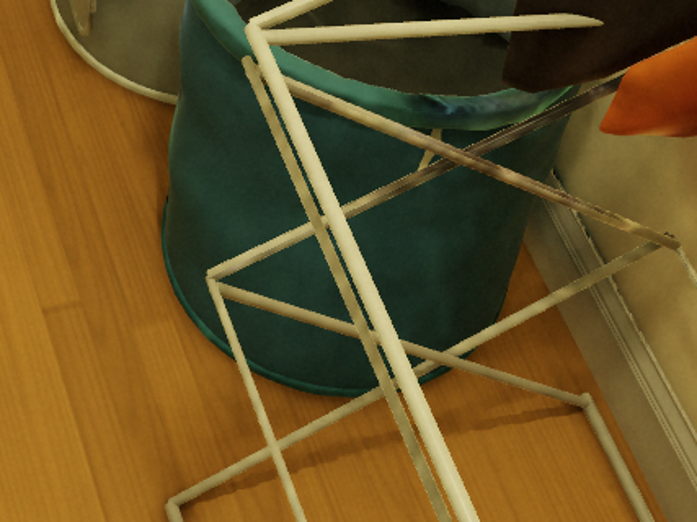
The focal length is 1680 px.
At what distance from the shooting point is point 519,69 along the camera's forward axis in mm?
1442

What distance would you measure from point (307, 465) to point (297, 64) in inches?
21.55

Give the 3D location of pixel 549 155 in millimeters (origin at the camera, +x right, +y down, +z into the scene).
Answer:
(225, -119, 1903)

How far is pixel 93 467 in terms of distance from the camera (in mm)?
1942

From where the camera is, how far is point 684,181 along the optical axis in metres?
1.833

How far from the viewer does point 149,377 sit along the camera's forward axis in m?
2.018

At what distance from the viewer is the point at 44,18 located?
90.70 inches

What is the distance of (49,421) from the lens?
1965mm

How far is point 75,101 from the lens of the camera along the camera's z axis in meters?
2.231

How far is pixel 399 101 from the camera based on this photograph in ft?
5.405

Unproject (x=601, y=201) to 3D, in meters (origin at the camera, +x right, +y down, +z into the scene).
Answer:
(0.300, -0.072, 2.019)

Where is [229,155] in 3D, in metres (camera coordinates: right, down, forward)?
(-0.130, -0.115, 1.828)

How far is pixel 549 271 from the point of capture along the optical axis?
2170 millimetres
